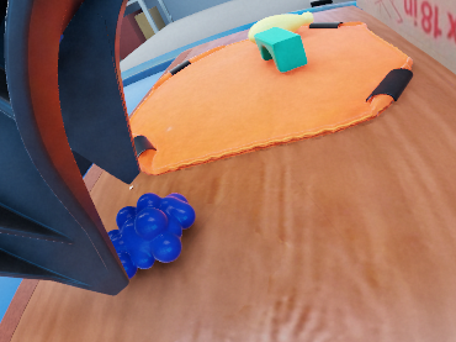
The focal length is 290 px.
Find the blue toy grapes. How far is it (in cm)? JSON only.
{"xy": [152, 240], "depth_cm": 14.4}
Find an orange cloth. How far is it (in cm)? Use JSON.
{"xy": [364, 79], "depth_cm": 19.5}
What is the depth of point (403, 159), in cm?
13.2
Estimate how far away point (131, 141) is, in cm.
15.4
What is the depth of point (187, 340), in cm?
11.6
